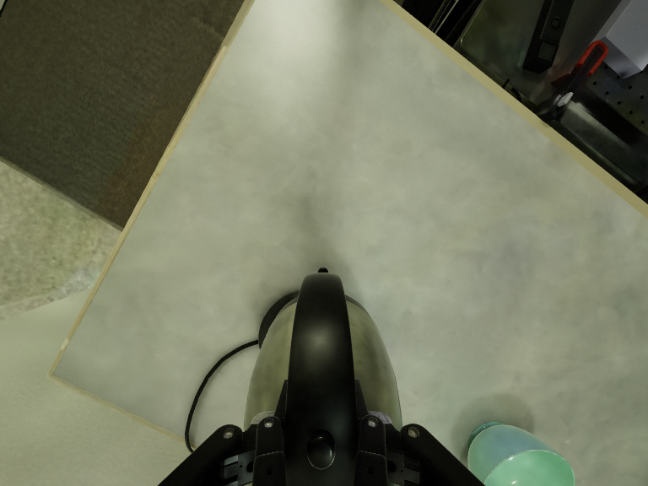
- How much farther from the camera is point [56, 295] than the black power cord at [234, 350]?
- 29.1 inches
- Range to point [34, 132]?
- 38.7 inches
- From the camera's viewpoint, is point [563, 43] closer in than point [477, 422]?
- yes
